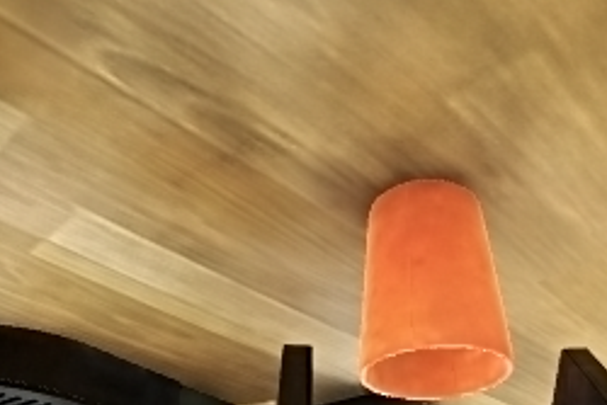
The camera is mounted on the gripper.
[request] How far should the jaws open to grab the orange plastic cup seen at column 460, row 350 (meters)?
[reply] 0.035 m
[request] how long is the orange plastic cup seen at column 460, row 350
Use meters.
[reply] 0.063 m
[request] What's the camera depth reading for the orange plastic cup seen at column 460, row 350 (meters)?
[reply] 0.194 m
